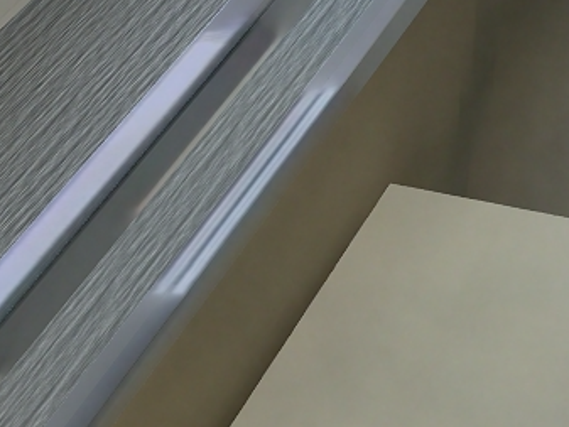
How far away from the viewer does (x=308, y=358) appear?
95.3 centimetres

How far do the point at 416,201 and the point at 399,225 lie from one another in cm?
3.5

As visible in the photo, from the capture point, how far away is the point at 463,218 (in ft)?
3.378

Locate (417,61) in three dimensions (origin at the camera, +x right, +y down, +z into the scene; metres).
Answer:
(0.136, -0.154, 1.106)

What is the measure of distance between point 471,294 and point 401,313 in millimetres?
66

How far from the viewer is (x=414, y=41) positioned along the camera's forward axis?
3.578 feet

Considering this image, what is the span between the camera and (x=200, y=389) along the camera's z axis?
88.3cm

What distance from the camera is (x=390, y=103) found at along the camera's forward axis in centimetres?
107.4

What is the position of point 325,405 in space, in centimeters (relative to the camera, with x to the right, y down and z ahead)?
(3.5, 16.6, 91.0)

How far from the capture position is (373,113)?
1048 mm

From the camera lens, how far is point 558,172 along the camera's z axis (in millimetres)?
1565

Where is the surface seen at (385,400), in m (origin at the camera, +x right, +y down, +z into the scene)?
(0.086, 0.159, 0.898)

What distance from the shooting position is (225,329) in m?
0.899

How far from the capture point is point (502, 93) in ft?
4.326
